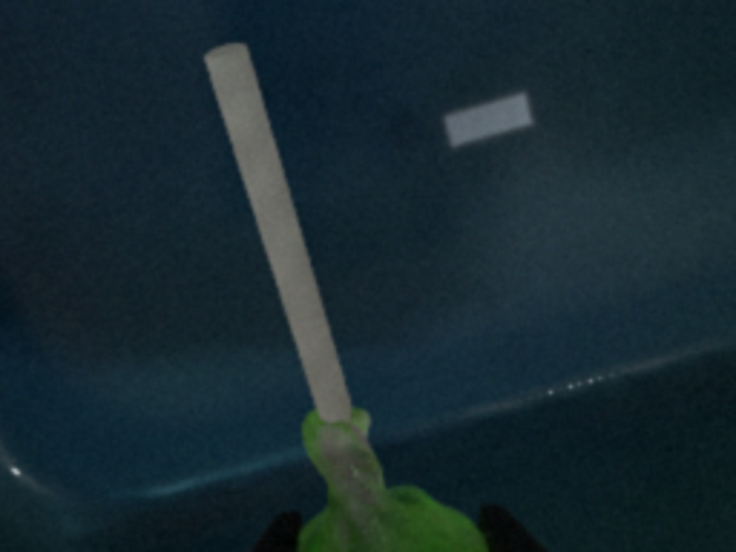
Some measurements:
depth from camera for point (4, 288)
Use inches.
The camera is 6.4 in from point (4, 288).
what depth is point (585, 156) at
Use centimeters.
15.6 cm from the camera.
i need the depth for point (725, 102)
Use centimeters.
Estimated at 15.2 cm.
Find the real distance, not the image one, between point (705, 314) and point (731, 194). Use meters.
That's roughly 0.026 m.
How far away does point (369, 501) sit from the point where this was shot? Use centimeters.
Roughly 9.1 cm from the viewpoint.
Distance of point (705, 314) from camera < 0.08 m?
No
